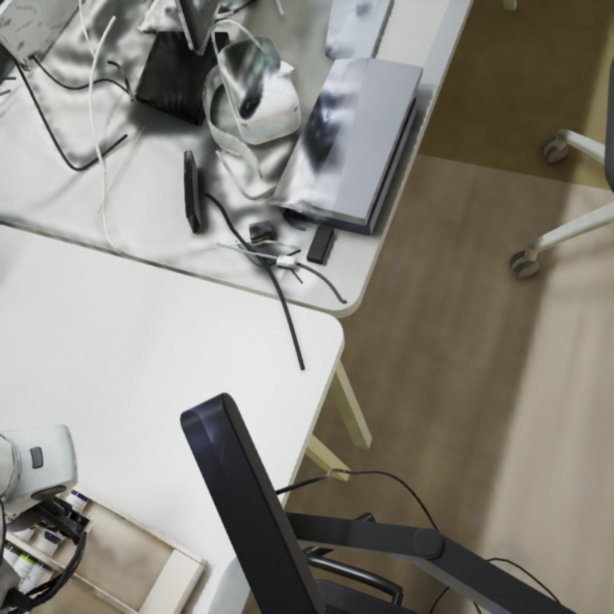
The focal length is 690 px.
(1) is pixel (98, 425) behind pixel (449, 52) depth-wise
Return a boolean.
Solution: False
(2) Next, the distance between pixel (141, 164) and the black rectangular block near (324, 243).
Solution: Approx. 353 millimeters
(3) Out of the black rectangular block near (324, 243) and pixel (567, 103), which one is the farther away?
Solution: Pixel (567, 103)
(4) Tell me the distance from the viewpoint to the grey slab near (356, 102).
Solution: Approx. 1065 millimeters
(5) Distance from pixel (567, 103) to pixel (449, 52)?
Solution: Approx. 1003 millimeters
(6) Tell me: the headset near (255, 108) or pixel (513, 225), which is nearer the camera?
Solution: The headset near (255, 108)
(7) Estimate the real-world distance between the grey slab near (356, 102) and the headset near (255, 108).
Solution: Approx. 156 millimeters
